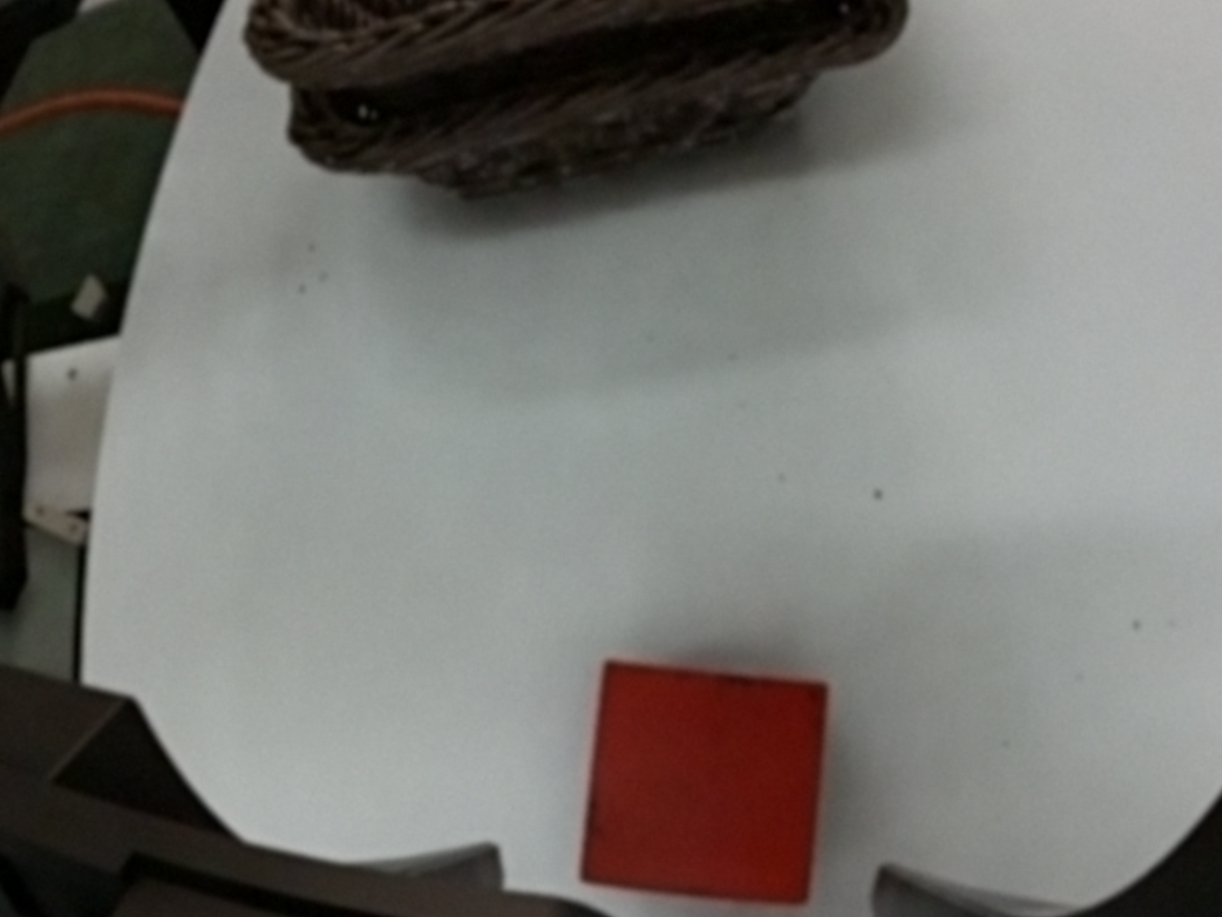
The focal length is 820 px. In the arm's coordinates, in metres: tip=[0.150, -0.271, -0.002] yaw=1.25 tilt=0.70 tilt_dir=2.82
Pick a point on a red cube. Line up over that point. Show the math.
Red cube: pixel (729, 748)
Going straight down, the gripper lands at: (689, 864)
Offset right in the picture ≈ 0.007 m
Offset up in the picture ≈ 0.026 m
Picture right, in the arm's axes = (cos(yaw), sin(yaw)) = (cos(1.25), sin(1.25)) = (0.315, 0.949)
Picture up, in the arm's axes = (-sin(yaw), cos(yaw)) = (-0.949, 0.315)
Move = offset right × picture right + offset up × picture up = 0.007 × (0.315, 0.949) + 0.026 × (-0.949, 0.315) = (-0.022, 0.015) m
New position = tip + move = (0.150, -0.271) + (-0.022, 0.015) = (0.128, -0.256) m
Distance to move = √((-0.022)² + 0.015²) = 0.027 m
Lined up already (within 0.02 m)? 0.027 ≥ 0.02, so no
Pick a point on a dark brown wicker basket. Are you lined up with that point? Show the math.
Dark brown wicker basket: pixel (722, 80)
Going straight down, the gripper lands at: (689, 864)
Offset right in the picture ≈ -0.002 m
Offset up in the picture ≈ 0.196 m
Picture right, in the arm's axes = (cos(yaw), sin(yaw)) = (cos(1.25), sin(1.25)) = (0.315, 0.949)
Picture up, in the arm's axes = (-sin(yaw), cos(yaw)) = (-0.949, 0.315)
Move = offset right × picture right + offset up × picture up = -0.002 × (0.315, 0.949) + 0.196 × (-0.949, 0.315) = (-0.187, 0.060) m
New position = tip + move = (0.150, -0.271) + (-0.187, 0.060) = (-0.037, -0.211) m
Distance to move = √((-0.187)² + 0.060²) = 0.196 m
Lined up (within 0.02 m)? 0.196 ≥ 0.02, so no
